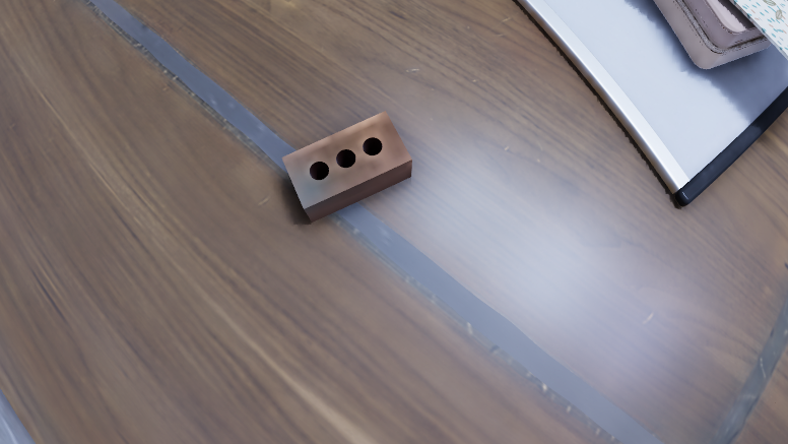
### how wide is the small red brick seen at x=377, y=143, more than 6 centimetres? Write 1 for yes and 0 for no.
0

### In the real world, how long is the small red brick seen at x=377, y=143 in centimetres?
I'd put the small red brick seen at x=377, y=143 at 6.7 centimetres.

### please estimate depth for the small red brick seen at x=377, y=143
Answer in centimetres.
It's about 30.3 centimetres away.

